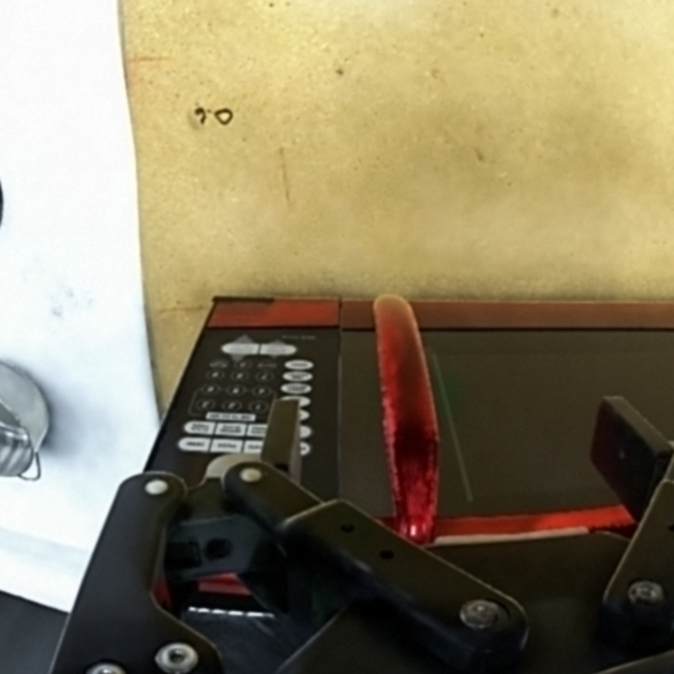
Input: The spot at pixel (350, 165) is how far from the camera?
Output: From where the picture was taken, the spot at pixel (350, 165) is about 42.2cm away.
Input: Estimate the camera's range to the silver metal pot located at (0, 418).
Output: The depth of the silver metal pot located at (0, 418) is 56.1cm.
Input: What depth would a depth sensor at the camera report for the spot at pixel (362, 323)?
Output: As far as I can tell, the spot at pixel (362, 323) is 41.1cm from the camera.
Input: What's the distance from my viewpoint to the spot at pixel (126, 512)?
Output: The spot at pixel (126, 512) appears at a camera distance of 9.7cm.
Input: Which object lies further away from the lens, the spot at pixel (62, 485) or the spot at pixel (662, 77)?
Output: Given the spot at pixel (62, 485) and the spot at pixel (662, 77), the farther one from the lens is the spot at pixel (62, 485).
